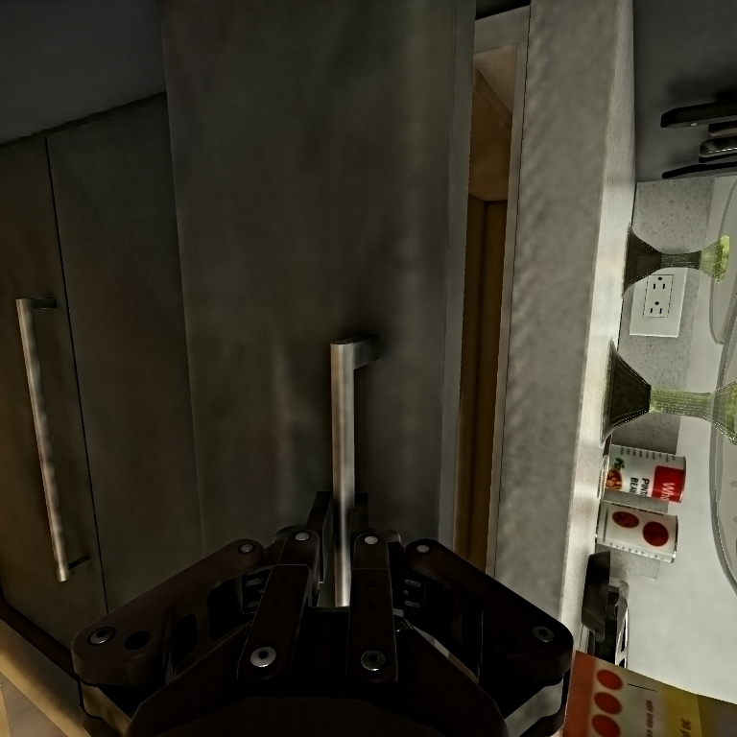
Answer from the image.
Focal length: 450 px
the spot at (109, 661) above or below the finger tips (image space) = below
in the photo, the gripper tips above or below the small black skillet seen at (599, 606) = above
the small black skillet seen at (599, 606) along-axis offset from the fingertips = 0.240 m
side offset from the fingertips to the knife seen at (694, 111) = 0.282 m to the right
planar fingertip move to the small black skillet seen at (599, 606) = 0.261 m to the right / 0.242 m down
